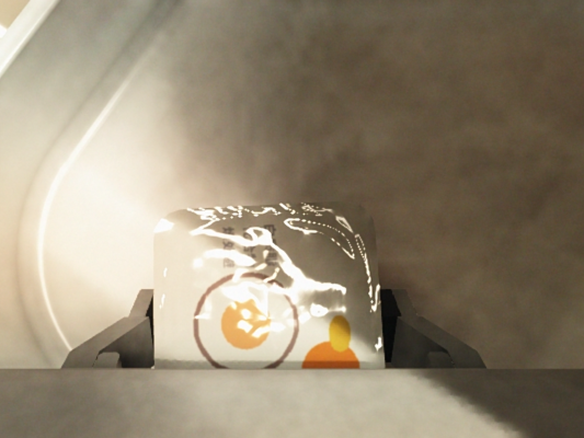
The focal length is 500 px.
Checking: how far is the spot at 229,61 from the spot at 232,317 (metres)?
0.120 metres.

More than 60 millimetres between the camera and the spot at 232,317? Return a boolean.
True

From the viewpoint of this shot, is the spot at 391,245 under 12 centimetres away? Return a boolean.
False

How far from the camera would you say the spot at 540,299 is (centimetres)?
20.1 centimetres.

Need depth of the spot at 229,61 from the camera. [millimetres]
211 millimetres.

